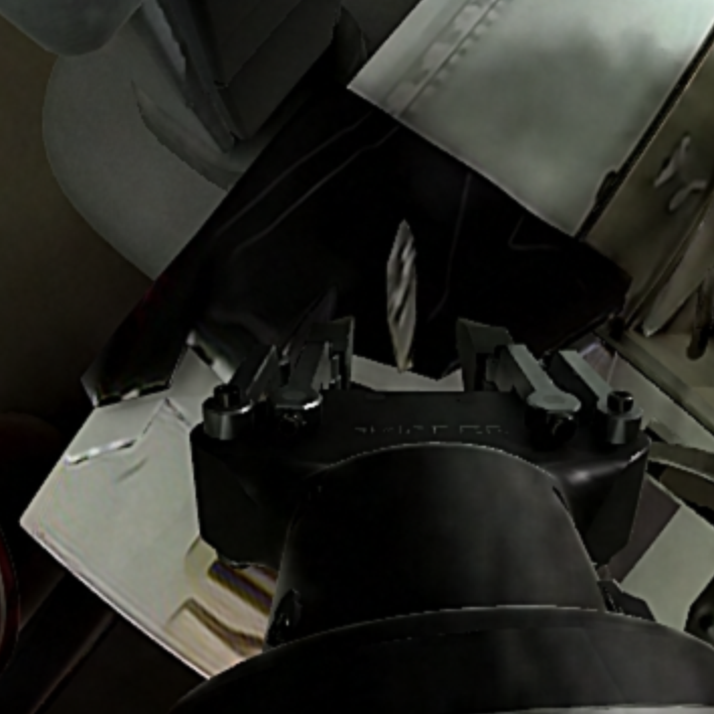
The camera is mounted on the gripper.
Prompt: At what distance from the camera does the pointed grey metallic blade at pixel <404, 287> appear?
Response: 25 cm

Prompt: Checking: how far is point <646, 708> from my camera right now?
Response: 3 cm

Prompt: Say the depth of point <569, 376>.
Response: 14 cm

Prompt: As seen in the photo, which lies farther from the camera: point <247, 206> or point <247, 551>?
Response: Point <247, 206>

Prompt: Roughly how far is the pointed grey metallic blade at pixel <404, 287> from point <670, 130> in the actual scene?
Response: 15 cm

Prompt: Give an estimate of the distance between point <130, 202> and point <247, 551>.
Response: 72 cm

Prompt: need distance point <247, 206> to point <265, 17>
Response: 20 cm

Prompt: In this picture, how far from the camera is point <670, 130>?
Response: 26 cm

